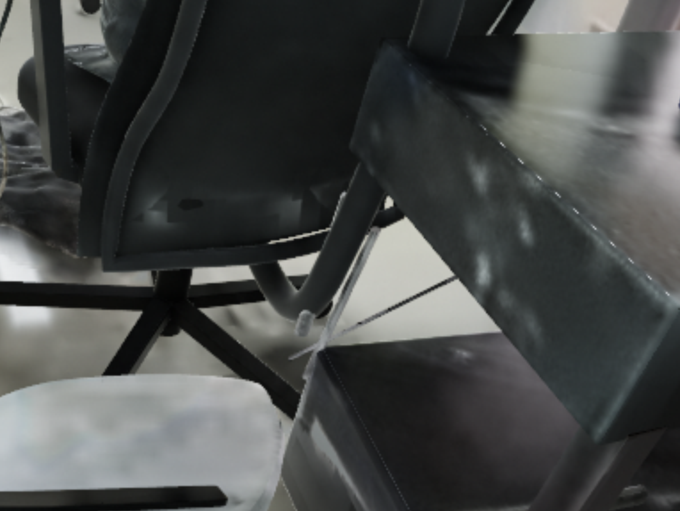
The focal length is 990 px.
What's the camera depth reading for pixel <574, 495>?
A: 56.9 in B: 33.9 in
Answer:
B
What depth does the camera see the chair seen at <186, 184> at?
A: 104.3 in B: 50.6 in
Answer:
B
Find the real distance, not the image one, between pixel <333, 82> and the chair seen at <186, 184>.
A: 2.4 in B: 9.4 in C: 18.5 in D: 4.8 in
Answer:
B
